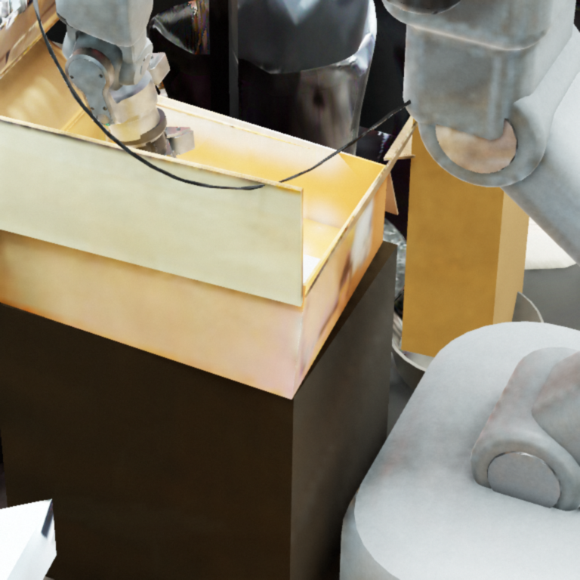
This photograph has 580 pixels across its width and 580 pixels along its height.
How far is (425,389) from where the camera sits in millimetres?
3095

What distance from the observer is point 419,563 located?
2840mm

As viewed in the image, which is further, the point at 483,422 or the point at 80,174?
the point at 483,422

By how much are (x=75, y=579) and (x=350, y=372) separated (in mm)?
520

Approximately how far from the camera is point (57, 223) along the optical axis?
276.1cm

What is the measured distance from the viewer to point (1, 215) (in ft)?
9.15

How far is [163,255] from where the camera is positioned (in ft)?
8.94

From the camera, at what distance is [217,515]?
293.9cm

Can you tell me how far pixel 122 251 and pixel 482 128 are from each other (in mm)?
472

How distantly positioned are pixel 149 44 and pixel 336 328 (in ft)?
1.47

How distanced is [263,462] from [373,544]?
7.05 inches

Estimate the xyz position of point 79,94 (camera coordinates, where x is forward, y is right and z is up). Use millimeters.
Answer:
(2987, -277, 258)

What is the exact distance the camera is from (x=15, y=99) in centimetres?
291.8

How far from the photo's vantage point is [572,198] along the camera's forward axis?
2615mm

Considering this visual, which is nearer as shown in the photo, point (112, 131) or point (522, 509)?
point (112, 131)

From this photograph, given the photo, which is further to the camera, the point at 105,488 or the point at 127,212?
the point at 105,488

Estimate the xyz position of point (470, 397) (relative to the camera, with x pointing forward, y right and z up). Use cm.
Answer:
(306.2, 24.4, -14.5)

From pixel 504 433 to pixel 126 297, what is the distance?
50.8cm

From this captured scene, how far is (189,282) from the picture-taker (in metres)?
2.74

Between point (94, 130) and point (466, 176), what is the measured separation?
0.61m

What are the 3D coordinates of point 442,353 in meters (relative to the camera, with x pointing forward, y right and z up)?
(3.161, 0.212, -0.089)
